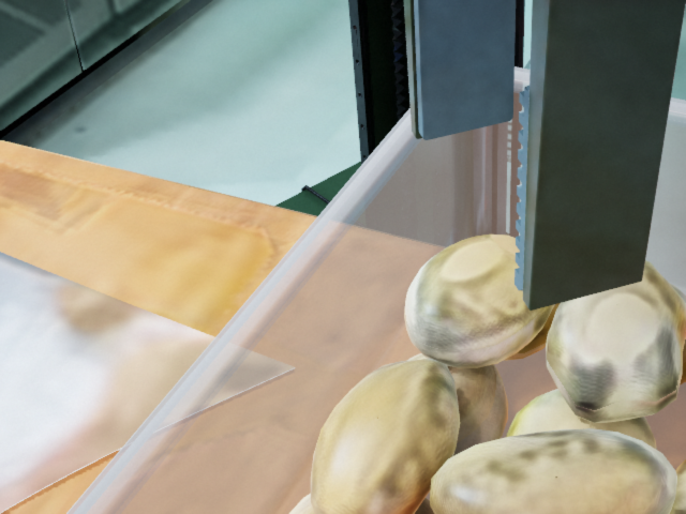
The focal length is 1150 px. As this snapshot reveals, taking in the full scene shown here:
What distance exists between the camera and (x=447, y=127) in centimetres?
26.7

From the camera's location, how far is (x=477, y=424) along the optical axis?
33.6 centimetres

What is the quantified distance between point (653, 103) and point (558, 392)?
15.3cm

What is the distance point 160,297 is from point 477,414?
0.133 m

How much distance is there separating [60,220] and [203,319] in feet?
0.289

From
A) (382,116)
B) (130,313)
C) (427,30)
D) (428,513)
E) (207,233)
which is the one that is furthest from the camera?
(382,116)

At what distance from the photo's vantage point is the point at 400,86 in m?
1.167

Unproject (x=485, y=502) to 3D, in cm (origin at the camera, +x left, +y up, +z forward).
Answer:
(-3.5, -6.1, 28.2)

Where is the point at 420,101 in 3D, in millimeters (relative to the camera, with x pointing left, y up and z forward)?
(-18, 36, 262)

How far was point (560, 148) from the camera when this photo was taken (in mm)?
197

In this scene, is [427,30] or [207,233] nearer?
[427,30]

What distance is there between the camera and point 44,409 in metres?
0.371

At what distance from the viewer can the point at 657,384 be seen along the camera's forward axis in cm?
31.5

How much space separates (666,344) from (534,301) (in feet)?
0.378

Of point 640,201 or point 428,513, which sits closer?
point 640,201

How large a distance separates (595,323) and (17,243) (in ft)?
0.758

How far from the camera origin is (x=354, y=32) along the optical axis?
118.0cm

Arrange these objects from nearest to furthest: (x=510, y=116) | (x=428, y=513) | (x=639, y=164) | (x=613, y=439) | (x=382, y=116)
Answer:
(x=639, y=164), (x=510, y=116), (x=613, y=439), (x=428, y=513), (x=382, y=116)

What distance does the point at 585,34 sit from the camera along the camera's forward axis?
183 millimetres

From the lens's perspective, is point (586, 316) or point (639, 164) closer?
point (639, 164)

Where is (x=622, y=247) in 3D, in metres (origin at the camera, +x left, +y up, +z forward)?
(-0.053, 0.002, 0.218)

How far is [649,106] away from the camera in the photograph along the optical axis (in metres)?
0.196

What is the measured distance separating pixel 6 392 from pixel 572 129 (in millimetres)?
246
